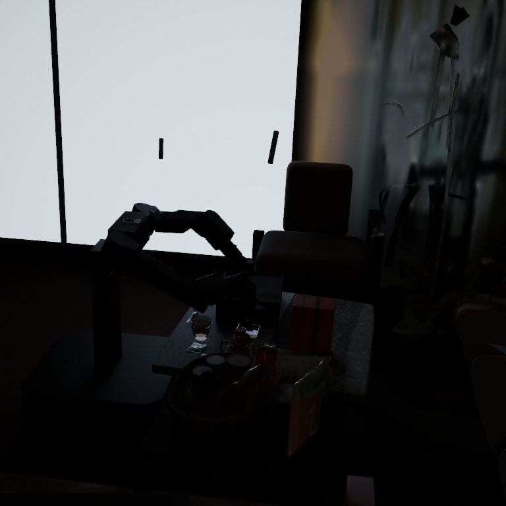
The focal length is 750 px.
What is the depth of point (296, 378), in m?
2.741
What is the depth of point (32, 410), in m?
3.134
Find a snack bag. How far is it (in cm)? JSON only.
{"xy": [302, 408], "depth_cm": 248.1}
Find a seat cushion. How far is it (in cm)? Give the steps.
Pixel: (303, 260)
Endpoints: (258, 252), (366, 260)
Apparent size = √((366 − 258)² + (260 − 252)²) = 108 px
True size ≈ 58.8 cm
Depth = focal length × true size ÷ apparent size = 750 × 58.8 ÷ 108 = 408.3 cm
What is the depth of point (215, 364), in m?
2.847
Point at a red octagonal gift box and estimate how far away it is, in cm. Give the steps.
Pixel: (300, 331)
Endpoints: (291, 322), (312, 324)
Apparent size = √((312 − 291)² + (324 − 322)²) = 21 px
True size ≈ 8.5 cm
Depth = focal length × true size ÷ apparent size = 750 × 8.5 ÷ 21 = 303.6 cm
